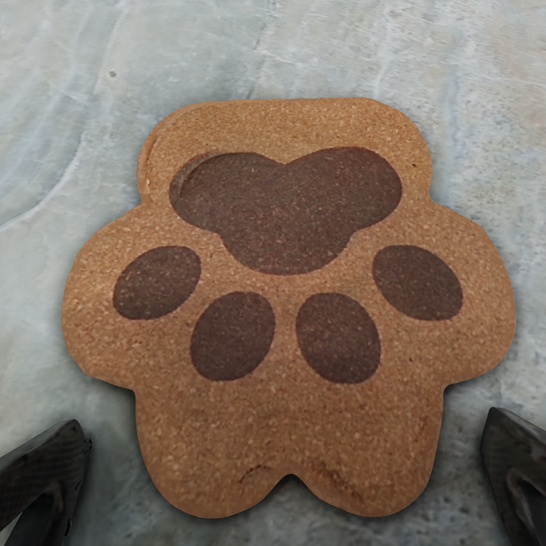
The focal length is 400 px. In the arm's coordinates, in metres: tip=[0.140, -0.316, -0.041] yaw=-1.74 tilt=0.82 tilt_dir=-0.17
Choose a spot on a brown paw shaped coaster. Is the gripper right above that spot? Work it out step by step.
Brown paw shaped coaster: at (279, 352)
Spot straight below the gripper: (279, 433)
Error right in the picture ≈ 0.001 m
Error up in the picture ≈ 0.018 m
Picture right, in the arm's axes = (cos(yaw), sin(yaw)) = (cos(-1.74), sin(-1.74)) = (-0.168, -0.986)
Picture up, in the arm's axes = (-sin(yaw), cos(yaw)) = (0.986, -0.168)
Move = error right * picture right + error up * picture up = 0.001 * (-0.168, -0.986) + 0.018 * (0.986, -0.168) = (0.018, -0.004) m
Goal = tip + move = (0.140, -0.316) + (0.018, -0.004) = (0.158, -0.320) m
Distance to move = sqrt(0.018^2 + (-0.004)^2) = 0.018 m
Lined up (within 0.02 m)? 0.018 < 0.02, so yes
